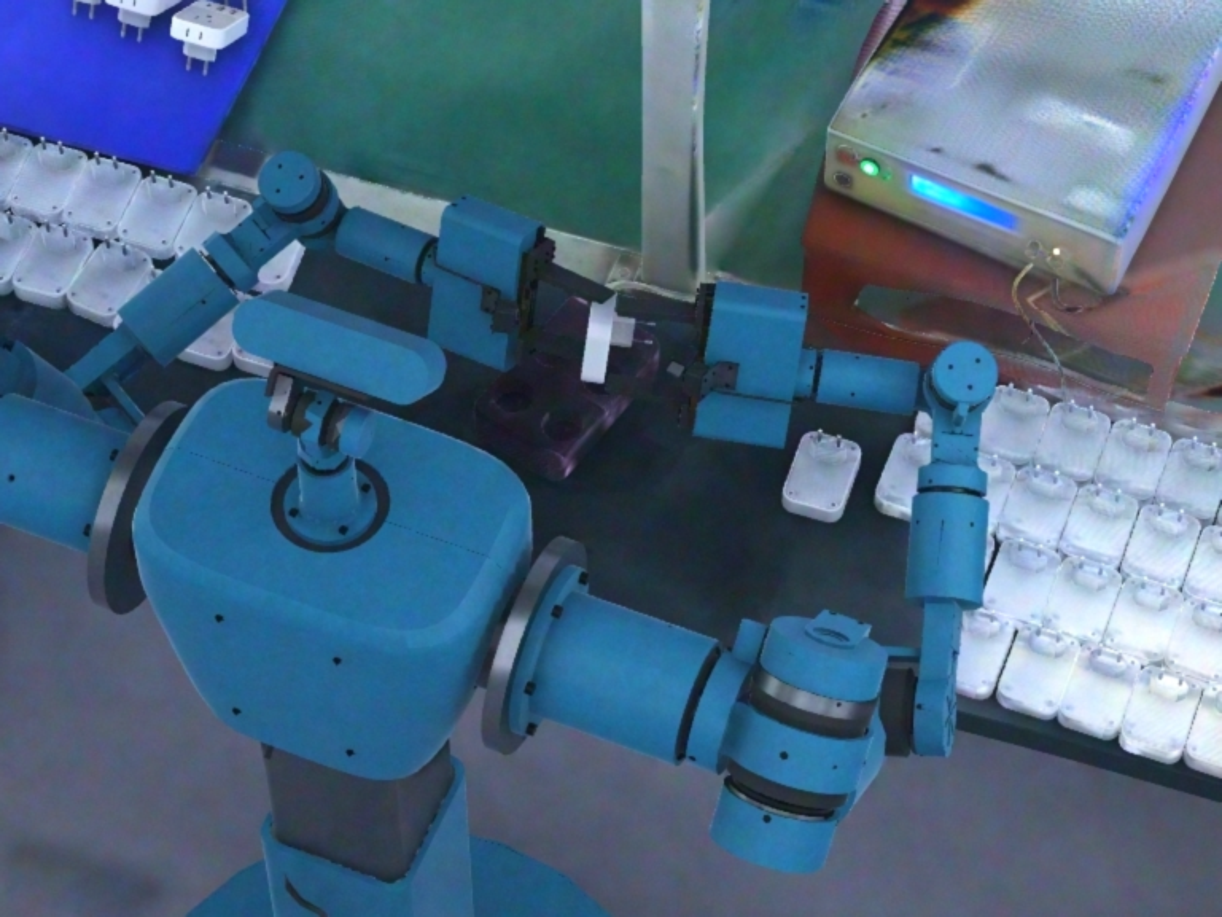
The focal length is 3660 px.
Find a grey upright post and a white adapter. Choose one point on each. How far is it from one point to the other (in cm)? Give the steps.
Grey upright post: at (681, 153), depth: about 343.0 cm
White adapter: at (610, 323), depth: about 325.0 cm
Gap in the image plane: about 17.9 cm
Depth gap = 343.0 - 325.0 = 18.0 cm
Straight-line distance = sqrt(gap in the image plane^2 + depth gap^2) = sqrt(17.9^2 + 18.0^2) = 25.4 cm
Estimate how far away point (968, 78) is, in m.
3.505
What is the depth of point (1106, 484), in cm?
348.3
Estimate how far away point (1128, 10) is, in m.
3.546
